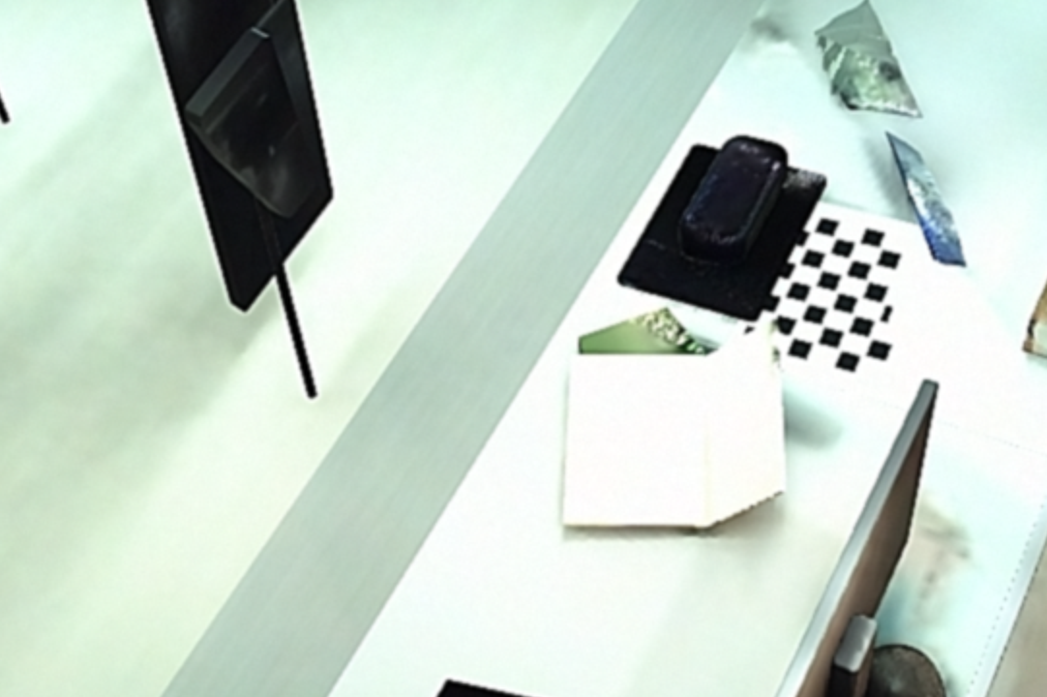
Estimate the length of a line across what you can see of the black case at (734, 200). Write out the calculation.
Actual size ≈ 10.8 cm
Endpoints: (700, 182), (766, 217)
Size in the image = sqrt((766 - 700)^2 + (217 - 182)^2) = 75 px
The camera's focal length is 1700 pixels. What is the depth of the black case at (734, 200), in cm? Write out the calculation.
Depth = focal length * actual size / size in the image = 1700 * 10.8 / 75 = 244.8 cm
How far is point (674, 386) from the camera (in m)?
2.309
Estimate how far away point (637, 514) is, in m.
2.193
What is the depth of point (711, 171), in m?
2.483
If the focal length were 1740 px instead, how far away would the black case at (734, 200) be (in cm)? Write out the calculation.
Depth = focal length * actual size / size in the image = 1740 * 10.8 / 75 = 250.6 cm
